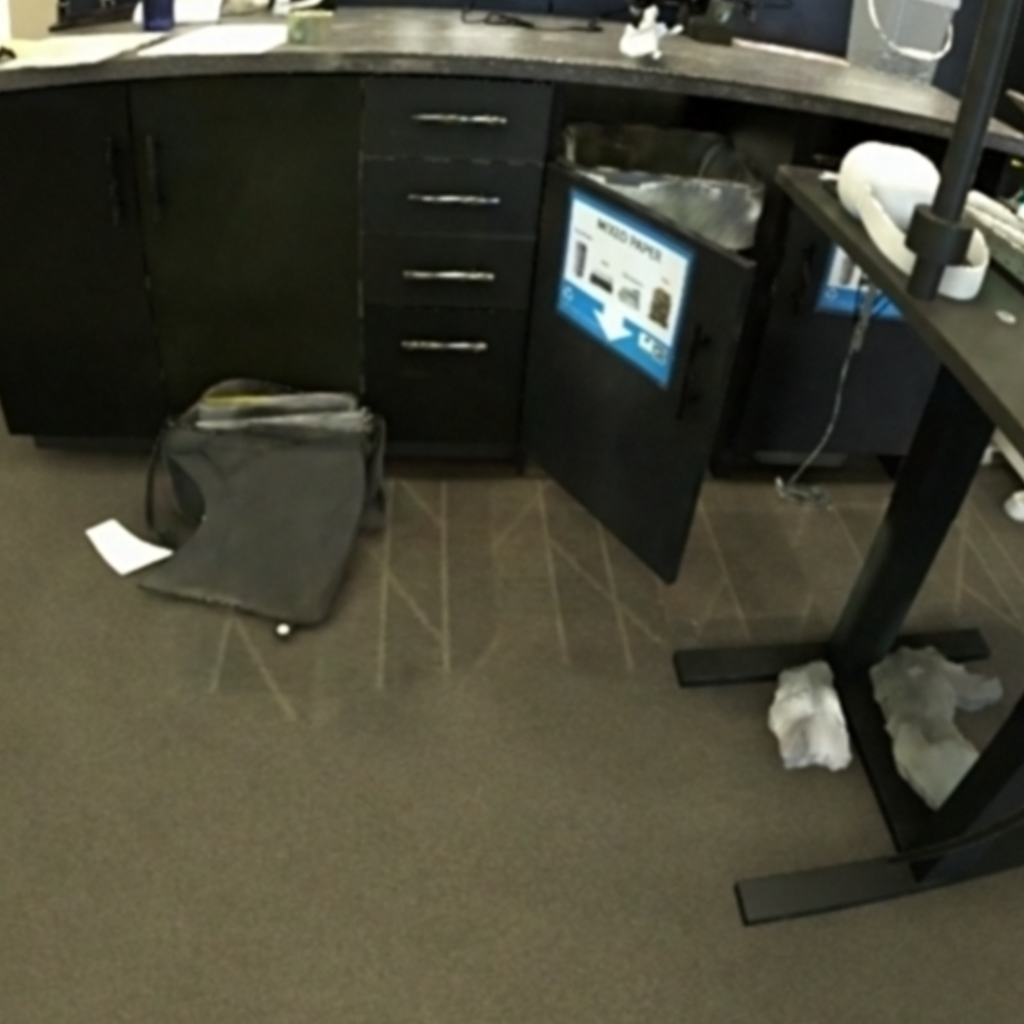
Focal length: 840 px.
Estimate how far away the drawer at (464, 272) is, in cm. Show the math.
Real span ≈ 30.6 cm
Opposite edges: (360, 269), (532, 274)
Span in the image = sqrt((532 - 360)^2 + (274 - 269)^2) = 172 px
Depth = focal length * real span / span in the image = 840 * 30.6 / 172 = 149.4 cm
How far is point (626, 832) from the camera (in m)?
1.118
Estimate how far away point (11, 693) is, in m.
1.134
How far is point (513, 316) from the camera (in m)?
1.526
